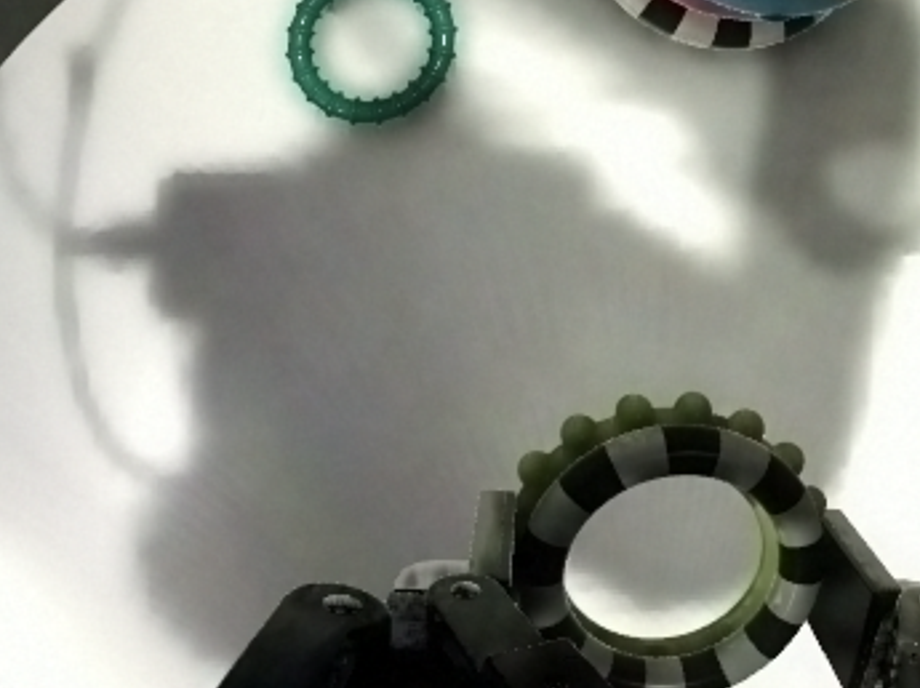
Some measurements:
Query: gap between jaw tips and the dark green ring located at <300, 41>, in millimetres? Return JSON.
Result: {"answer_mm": 217}
